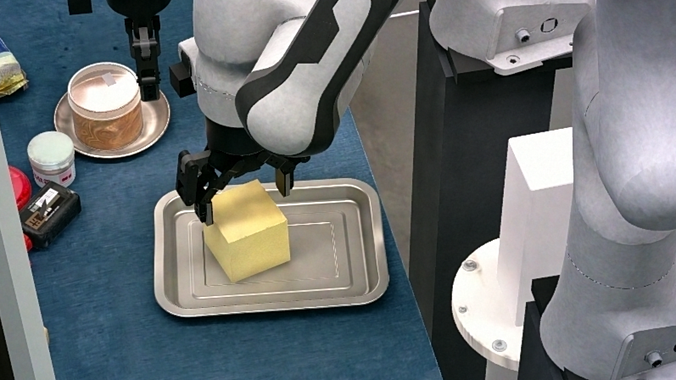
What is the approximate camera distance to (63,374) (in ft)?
6.527

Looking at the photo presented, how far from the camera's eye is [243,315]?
6.701ft

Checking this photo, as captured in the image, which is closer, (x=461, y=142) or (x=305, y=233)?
(x=305, y=233)

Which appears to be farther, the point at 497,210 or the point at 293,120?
the point at 497,210

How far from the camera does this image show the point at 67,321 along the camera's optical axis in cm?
203.8

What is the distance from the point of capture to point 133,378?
1985mm

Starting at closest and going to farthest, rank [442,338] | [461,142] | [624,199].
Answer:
[624,199], [461,142], [442,338]

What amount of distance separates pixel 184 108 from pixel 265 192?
0.782 feet

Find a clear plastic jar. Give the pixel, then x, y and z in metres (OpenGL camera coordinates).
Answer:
[125,128], at (-0.247, 0.071, -2.188)

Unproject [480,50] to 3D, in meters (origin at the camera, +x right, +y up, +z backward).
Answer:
(0.172, 0.168, -2.281)

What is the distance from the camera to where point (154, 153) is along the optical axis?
7.242ft

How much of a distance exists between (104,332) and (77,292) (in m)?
0.065

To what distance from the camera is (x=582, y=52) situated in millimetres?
1785

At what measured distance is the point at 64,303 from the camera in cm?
205.5

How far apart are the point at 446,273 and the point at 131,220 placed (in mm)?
585

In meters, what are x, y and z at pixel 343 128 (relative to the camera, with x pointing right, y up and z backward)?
(0.006, 0.073, -2.235)

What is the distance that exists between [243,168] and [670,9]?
0.556 m

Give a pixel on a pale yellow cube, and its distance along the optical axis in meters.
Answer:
(260, 233), 2.034 meters

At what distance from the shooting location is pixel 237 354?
79.02 inches

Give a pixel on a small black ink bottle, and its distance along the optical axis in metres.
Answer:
(40, 213), 2.102 metres
